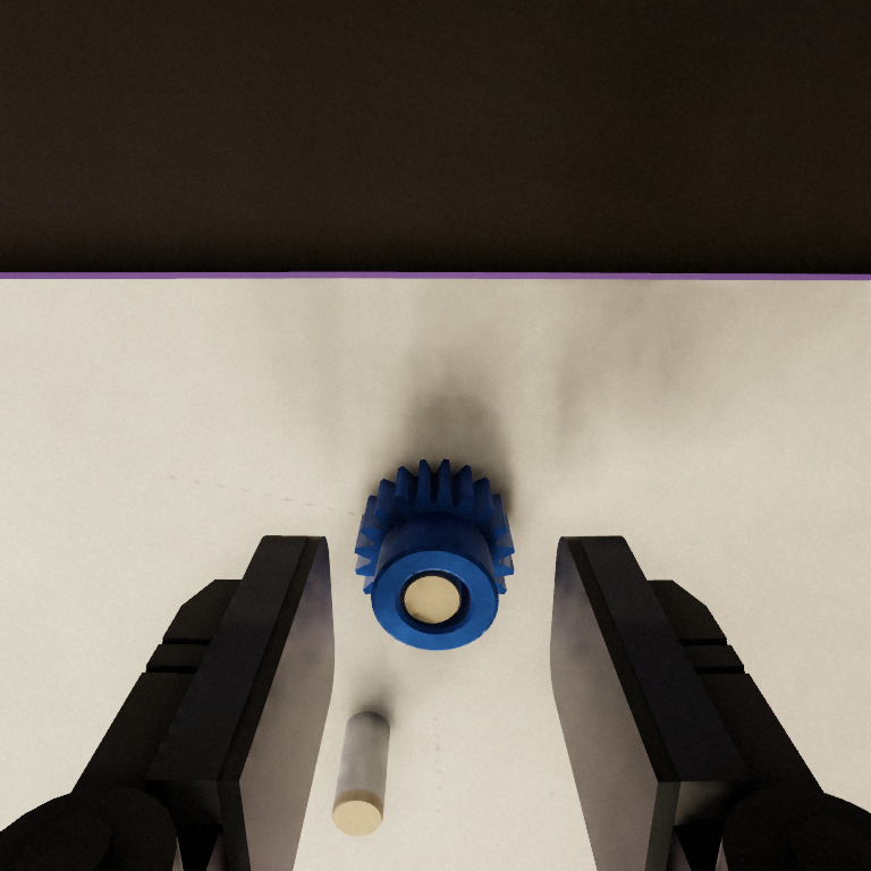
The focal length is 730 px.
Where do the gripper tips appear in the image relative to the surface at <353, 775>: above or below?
Above.

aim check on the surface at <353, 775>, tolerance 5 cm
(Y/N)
Y.

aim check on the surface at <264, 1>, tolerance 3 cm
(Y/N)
N.

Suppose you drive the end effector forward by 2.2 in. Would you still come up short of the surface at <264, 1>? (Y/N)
N.

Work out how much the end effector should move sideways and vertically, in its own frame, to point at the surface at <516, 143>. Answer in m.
0.010 m right, 0.052 m up.

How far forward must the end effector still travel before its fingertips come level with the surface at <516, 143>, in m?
0.036 m.

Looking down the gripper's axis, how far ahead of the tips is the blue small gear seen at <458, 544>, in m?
0.010 m.

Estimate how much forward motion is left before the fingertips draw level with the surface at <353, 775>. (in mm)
15 mm.

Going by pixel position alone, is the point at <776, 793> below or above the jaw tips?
Below.

